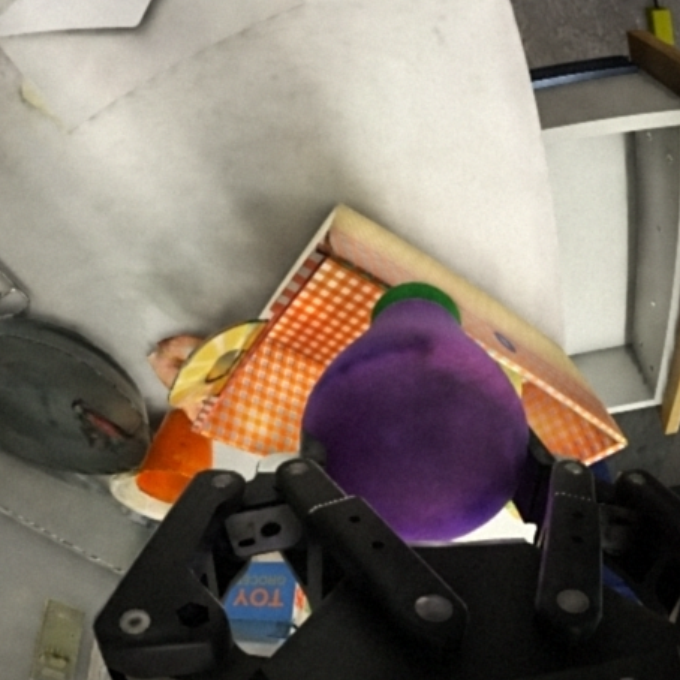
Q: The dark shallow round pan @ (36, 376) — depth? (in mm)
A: 451 mm.
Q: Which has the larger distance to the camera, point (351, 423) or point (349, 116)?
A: Point (349, 116).
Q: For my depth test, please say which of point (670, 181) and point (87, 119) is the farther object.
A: Point (670, 181).
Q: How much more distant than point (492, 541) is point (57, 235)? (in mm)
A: 232 mm.
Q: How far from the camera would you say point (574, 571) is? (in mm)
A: 78 mm.
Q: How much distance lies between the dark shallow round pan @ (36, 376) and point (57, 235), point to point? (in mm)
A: 195 mm.
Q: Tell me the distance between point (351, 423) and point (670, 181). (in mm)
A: 403 mm.
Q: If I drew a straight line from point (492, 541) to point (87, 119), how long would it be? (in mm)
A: 311 mm.
